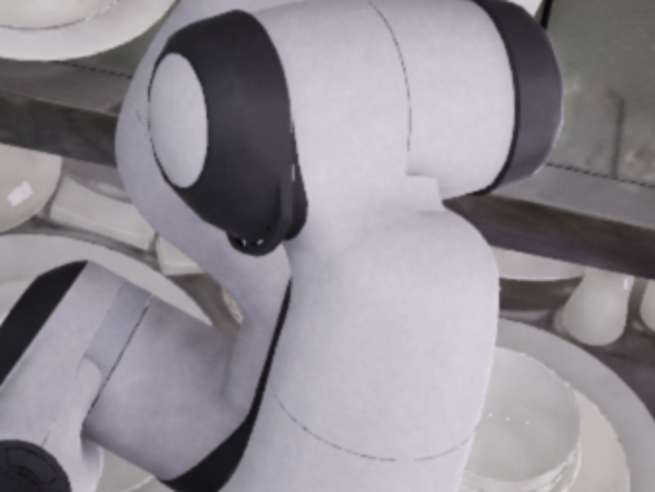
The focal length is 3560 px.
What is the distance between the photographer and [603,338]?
8.428ft

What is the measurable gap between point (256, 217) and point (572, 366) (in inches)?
31.36

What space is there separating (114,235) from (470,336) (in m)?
0.837

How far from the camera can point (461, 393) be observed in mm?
1776

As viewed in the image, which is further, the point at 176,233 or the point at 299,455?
the point at 176,233

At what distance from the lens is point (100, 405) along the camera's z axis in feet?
6.908

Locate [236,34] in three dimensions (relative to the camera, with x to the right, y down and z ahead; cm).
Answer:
(-4.5, -10.4, 174.8)

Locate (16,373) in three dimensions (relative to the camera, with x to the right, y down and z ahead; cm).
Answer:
(-18.4, 7.6, 210.3)

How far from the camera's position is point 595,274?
2539 mm

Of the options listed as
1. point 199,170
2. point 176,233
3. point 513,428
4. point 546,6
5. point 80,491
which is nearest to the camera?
point 199,170

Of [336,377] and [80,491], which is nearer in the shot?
[336,377]

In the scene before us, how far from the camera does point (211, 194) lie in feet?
5.747

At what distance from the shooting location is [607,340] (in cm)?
257.2

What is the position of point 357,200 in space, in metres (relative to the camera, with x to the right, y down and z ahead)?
(0.015, -0.023, 1.762)

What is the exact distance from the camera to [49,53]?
7.014 feet

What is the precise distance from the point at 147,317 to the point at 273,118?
1.323ft

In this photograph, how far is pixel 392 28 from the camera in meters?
1.775

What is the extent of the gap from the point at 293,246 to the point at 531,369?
65.6 cm

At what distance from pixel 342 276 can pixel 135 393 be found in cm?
37.6

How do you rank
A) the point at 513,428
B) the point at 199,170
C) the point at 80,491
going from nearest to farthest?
1. the point at 199,170
2. the point at 80,491
3. the point at 513,428

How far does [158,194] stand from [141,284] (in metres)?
0.583

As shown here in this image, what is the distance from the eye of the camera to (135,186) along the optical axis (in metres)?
1.946

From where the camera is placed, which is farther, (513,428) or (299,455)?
(513,428)
